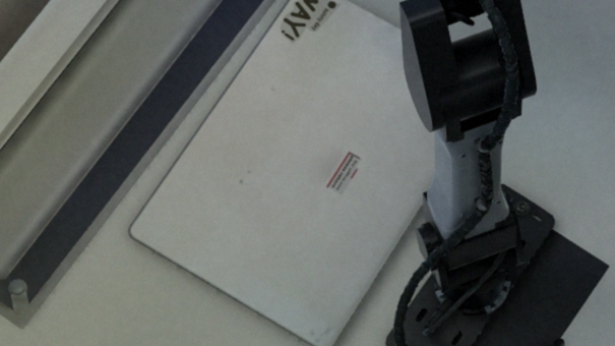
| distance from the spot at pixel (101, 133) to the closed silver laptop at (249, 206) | 0.16 m |
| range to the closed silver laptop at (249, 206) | 2.12 m |
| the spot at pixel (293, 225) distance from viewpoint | 2.11 m |
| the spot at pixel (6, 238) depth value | 2.08 m |
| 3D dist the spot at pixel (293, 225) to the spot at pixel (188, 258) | 0.11 m |
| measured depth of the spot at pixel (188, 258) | 2.10 m |
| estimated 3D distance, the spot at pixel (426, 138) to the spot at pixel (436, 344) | 0.21 m |
